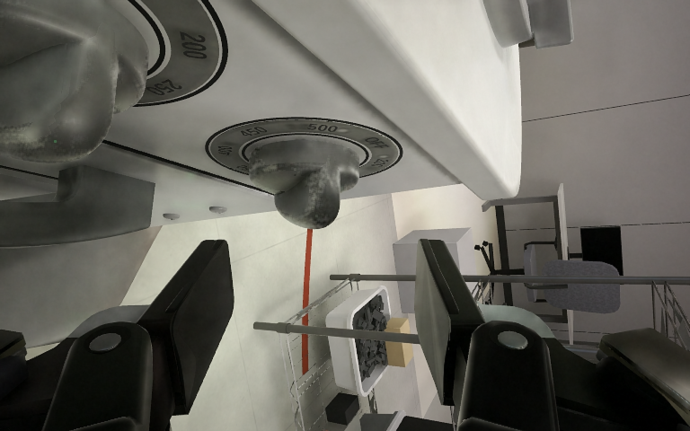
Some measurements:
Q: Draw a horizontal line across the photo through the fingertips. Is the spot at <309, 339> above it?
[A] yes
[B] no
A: [B] no
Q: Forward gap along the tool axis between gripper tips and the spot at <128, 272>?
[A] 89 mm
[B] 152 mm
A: [B] 152 mm
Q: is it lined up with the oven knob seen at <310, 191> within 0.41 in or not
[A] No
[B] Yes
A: [A] No
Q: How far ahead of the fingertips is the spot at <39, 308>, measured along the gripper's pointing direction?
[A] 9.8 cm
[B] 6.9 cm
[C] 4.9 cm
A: [A] 9.8 cm
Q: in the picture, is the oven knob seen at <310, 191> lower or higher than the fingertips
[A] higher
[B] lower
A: [A] higher
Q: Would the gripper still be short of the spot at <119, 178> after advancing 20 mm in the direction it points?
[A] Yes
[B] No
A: [A] Yes
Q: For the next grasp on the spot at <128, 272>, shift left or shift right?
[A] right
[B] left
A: [B] left
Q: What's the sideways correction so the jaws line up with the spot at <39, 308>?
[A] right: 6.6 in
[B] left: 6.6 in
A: [B] left: 6.6 in
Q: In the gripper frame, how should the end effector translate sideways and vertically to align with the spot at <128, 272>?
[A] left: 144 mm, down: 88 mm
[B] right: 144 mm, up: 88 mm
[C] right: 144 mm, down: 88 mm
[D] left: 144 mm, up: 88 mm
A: [A] left: 144 mm, down: 88 mm
